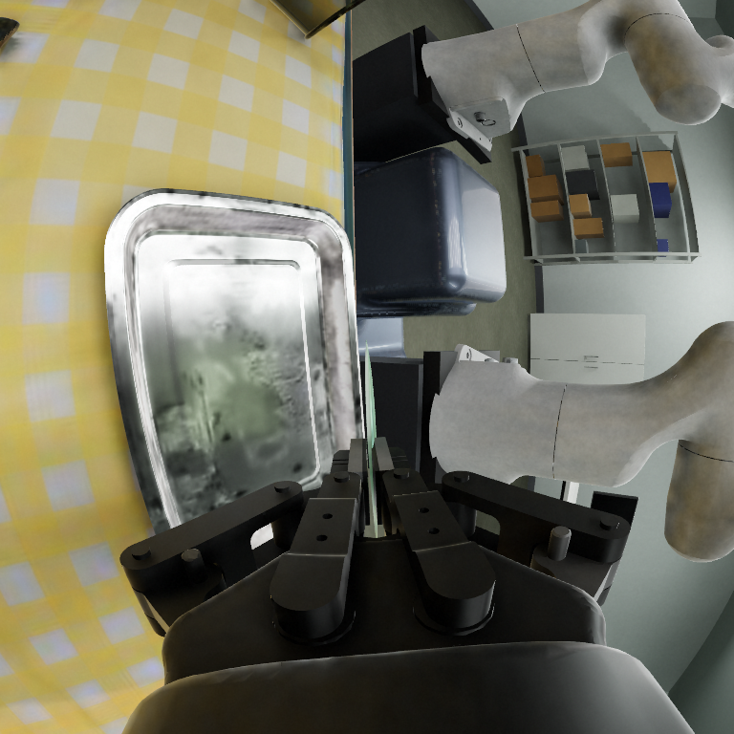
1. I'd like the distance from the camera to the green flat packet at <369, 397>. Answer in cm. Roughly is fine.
Around 13 cm
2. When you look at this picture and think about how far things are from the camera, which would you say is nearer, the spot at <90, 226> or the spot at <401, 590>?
The spot at <401, 590>
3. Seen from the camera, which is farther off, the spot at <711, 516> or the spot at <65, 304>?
The spot at <711, 516>
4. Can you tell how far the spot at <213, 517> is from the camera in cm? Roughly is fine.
Around 9 cm
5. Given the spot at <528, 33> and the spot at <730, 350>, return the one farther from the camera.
The spot at <528, 33>
